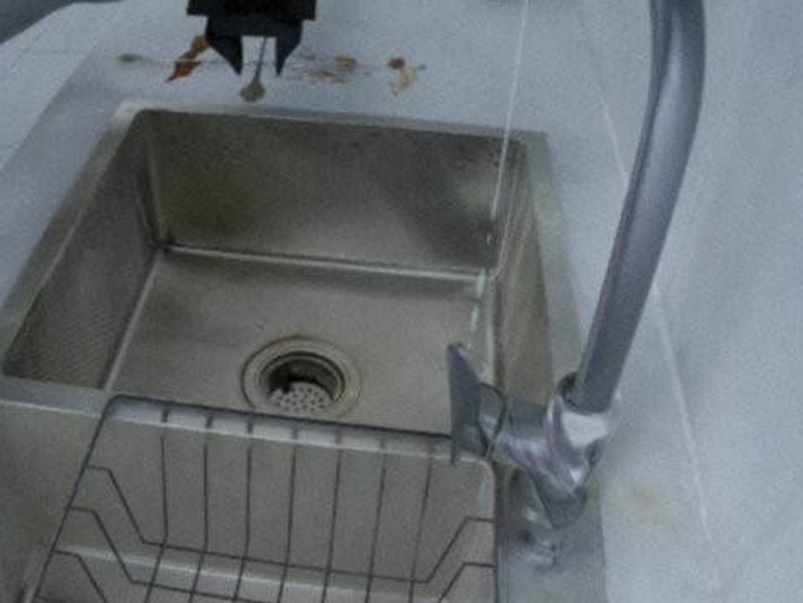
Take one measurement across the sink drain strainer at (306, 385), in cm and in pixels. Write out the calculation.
Physical size ≈ 7.3 cm
Edges: (263, 385), (340, 385)
Size in the image = 340 − 263 = 77 px
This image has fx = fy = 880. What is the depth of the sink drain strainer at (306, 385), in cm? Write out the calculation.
Depth = focal length × physical size / size in the image = 880 × 7.3 / 77 = 83.4 cm
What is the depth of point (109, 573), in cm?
66.0
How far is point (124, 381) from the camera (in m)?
0.81
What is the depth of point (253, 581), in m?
0.66
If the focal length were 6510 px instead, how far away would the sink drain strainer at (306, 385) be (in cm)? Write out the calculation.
Depth = focal length × physical size / size in the image = 6510 × 7.3 / 77 = 617.2 cm
